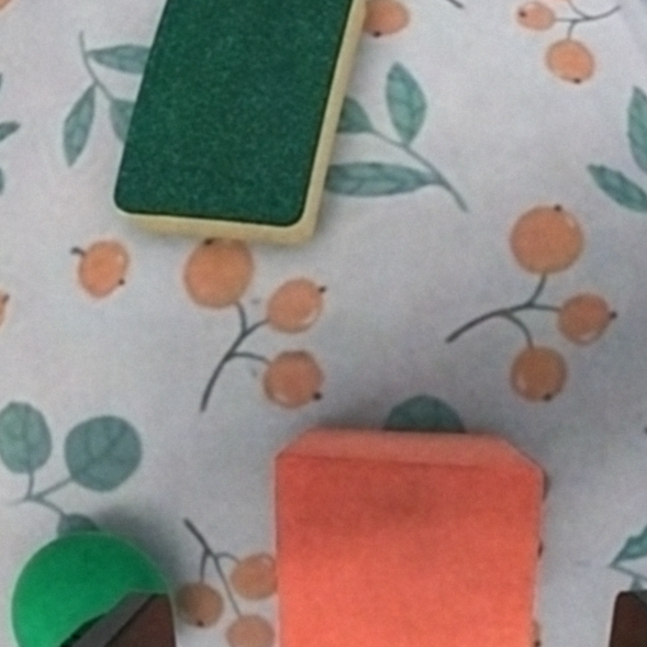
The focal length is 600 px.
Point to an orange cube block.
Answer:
[390,604]

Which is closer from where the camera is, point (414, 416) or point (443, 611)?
point (443, 611)

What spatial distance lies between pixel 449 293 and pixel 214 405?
0.315 ft

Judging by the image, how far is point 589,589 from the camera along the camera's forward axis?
0.665 feet

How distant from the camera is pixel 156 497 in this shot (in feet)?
0.727

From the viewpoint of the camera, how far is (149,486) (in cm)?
22.2

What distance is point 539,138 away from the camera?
0.216 metres

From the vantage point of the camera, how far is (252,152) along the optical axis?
189 mm

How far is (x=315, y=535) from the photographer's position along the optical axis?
148mm

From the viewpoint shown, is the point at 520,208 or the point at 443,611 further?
the point at 520,208

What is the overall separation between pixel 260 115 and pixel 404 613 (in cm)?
15.7

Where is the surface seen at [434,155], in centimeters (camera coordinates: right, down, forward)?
(4.0, -6.4, 22.0)

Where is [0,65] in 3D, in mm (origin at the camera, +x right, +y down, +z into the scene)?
(-152, -128, 242)

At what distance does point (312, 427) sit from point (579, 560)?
0.116m

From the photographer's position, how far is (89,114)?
0.235 m

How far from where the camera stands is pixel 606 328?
20.9cm

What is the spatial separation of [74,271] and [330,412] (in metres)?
0.118

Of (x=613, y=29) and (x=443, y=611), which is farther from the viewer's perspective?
(x=613, y=29)
